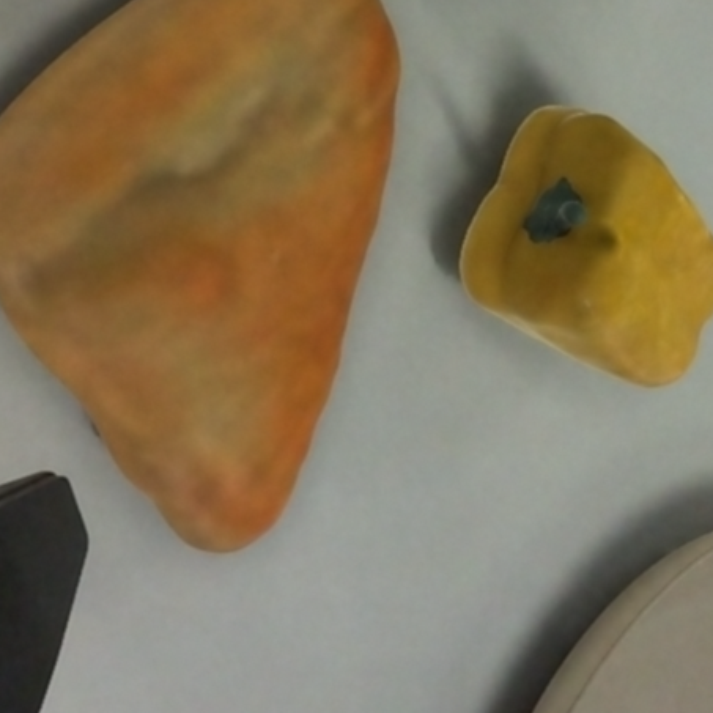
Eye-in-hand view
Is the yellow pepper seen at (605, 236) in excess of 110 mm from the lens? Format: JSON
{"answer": true}
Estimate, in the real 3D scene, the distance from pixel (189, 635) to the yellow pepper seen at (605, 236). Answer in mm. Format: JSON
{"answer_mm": 148}
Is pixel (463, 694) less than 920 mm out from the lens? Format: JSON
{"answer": true}
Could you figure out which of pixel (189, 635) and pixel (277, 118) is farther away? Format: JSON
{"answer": "pixel (189, 635)"}
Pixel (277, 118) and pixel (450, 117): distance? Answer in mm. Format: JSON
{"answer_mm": 81}
